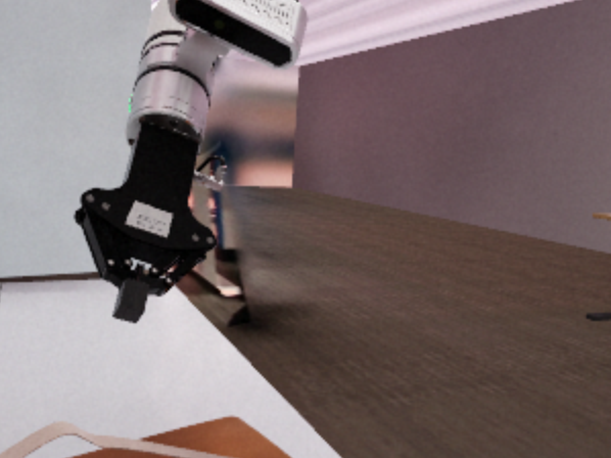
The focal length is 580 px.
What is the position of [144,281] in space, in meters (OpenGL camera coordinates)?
(-0.100, -0.033, -0.348)

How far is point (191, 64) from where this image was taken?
427 millimetres

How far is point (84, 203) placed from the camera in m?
0.35

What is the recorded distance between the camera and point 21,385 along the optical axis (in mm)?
738

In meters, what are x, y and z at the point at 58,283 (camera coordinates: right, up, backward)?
(-0.572, -0.127, -1.286)

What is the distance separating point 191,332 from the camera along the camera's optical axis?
3.322 ft

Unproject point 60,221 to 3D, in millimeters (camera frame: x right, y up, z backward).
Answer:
(-534, 13, -1225)

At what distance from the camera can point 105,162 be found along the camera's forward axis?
125.0 centimetres

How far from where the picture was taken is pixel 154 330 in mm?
1008

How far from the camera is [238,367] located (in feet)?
2.84

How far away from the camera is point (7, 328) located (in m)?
0.96

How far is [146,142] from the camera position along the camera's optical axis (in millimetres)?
396

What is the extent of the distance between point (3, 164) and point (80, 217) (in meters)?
0.94
